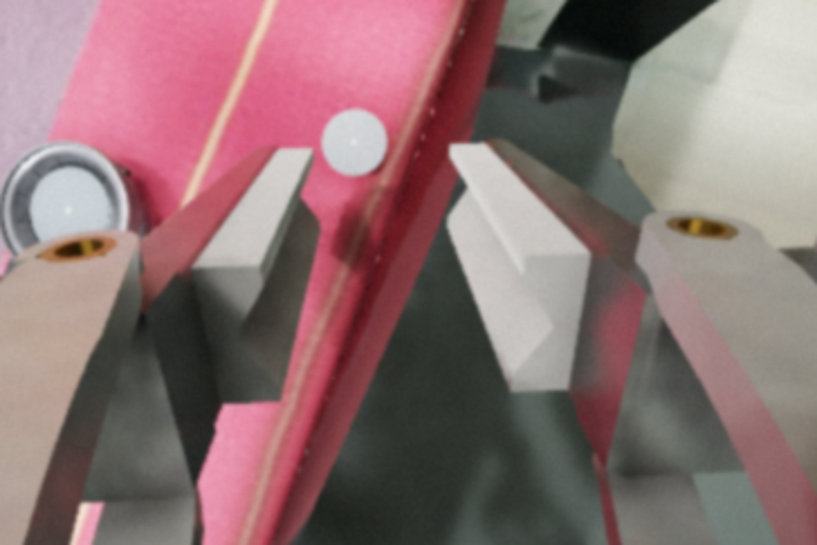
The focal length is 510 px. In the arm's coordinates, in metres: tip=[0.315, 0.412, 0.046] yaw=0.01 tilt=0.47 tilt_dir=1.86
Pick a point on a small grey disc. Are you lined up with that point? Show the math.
Small grey disc: at (357, 151)
Spot straight below the gripper: (391, 199)
Error right in the image ≈ -0.007 m
Error up in the image ≈ 0.012 m
Image right, in the arm's axes = (cos(yaw), sin(yaw)) = (cos(0.01), sin(0.01)) = (1.000, 0.010)
Image up, in the arm's axes = (-sin(yaw), cos(yaw)) = (-0.010, 1.000)
Move = error right × image right + error up × image up = -0.007 × (1.000, 0.010) + 0.012 × (-0.010, 1.000) = (-0.007, 0.012) m
Target = tip + move = (0.315, 0.412) + (-0.007, 0.012) = (0.308, 0.424) m
Distance to move = √((-0.007)² + 0.012²) = 0.014 m
Lined up (within 0.02 m)? 0.014 < 0.02, so yes
